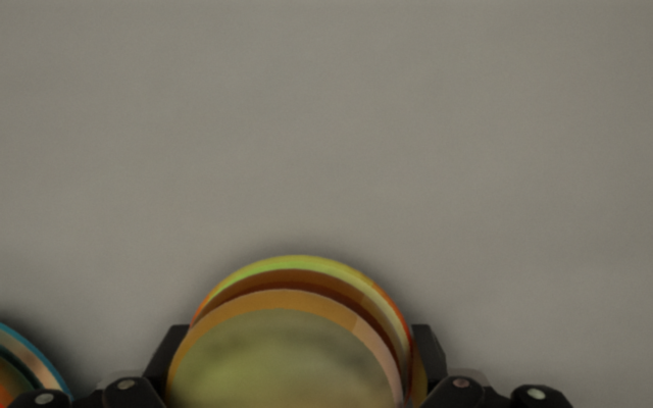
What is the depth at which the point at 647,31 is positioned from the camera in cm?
18.1

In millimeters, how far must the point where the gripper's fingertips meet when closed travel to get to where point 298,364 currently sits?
55

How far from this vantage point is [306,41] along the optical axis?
0.598 feet

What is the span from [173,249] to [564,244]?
12.9 cm

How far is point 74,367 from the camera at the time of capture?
0.199 metres

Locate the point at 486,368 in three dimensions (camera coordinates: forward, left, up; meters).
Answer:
(0.198, -0.055, -0.056)

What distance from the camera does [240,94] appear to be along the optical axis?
185 millimetres

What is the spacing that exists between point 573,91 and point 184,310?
146 millimetres

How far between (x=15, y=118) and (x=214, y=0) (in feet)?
0.245

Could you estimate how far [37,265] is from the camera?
7.64 inches

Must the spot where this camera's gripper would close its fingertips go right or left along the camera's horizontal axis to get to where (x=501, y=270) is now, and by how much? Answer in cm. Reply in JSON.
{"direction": "right", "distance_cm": 6.7}

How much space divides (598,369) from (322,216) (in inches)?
4.25

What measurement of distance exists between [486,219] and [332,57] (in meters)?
0.073

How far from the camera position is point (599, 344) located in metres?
0.197

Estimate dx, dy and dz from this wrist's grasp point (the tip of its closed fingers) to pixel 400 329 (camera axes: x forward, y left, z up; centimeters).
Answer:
(-2.1, -3.2, 0.8)

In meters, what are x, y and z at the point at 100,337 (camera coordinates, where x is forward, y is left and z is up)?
(0.198, 0.077, -0.045)

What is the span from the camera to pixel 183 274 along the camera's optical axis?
19.4 centimetres

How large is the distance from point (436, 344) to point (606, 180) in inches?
3.04

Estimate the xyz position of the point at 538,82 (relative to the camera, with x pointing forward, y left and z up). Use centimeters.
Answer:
(18.4, -6.7, 3.9)

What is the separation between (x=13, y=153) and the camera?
18.8cm

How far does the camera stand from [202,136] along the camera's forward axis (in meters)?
0.187
